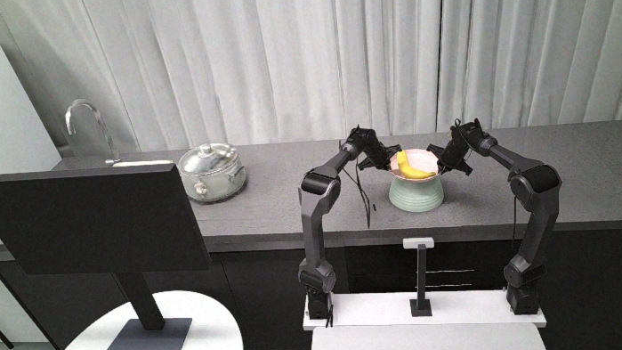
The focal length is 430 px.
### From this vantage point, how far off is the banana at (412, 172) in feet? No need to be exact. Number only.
5

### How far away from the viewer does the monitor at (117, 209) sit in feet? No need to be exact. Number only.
3

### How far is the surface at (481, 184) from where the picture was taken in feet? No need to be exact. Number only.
5

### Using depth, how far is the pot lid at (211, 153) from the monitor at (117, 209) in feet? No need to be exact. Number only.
2

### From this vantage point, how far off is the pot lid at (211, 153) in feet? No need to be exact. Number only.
5

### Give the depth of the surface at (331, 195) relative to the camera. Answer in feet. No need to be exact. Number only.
4

